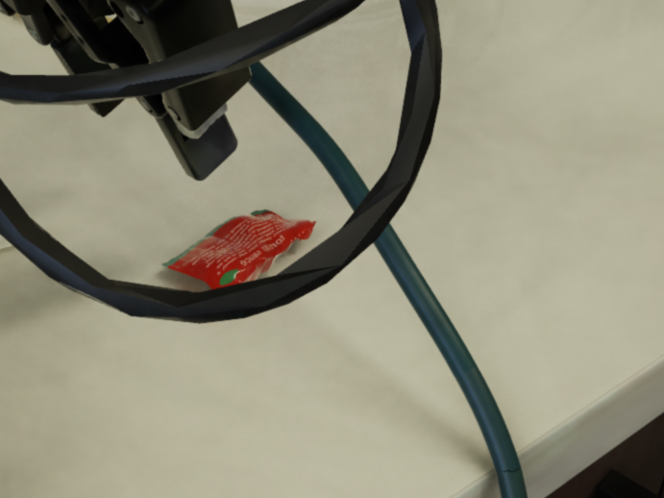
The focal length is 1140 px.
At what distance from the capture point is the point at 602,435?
44.3 cm

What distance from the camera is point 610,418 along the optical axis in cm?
44.0

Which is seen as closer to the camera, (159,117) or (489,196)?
(159,117)

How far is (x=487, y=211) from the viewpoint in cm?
52.6

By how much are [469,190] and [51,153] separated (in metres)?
0.20

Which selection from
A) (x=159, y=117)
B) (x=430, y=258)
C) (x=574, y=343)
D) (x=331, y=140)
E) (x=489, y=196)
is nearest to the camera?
(x=159, y=117)

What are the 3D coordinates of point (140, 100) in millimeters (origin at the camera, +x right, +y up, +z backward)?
(-62, 48, -367)

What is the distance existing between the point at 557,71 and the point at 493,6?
9.5 cm

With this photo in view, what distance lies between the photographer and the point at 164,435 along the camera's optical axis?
0.39m

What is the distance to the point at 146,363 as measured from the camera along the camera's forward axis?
0.42 m

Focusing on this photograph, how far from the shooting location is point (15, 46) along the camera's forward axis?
631mm

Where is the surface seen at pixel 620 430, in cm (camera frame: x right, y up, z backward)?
(11.4, -7.2, -45.3)

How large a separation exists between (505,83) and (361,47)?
0.288ft

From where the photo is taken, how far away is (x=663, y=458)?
1.882 ft

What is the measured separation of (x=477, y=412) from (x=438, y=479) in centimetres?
2.6

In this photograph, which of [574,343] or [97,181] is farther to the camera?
[97,181]

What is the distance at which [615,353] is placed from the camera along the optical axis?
17.62 inches

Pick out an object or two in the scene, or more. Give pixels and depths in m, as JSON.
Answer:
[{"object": "dark teal power cable", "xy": [425, 297], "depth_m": 0.389}, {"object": "red packet", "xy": [236, 243], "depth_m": 0.468}]
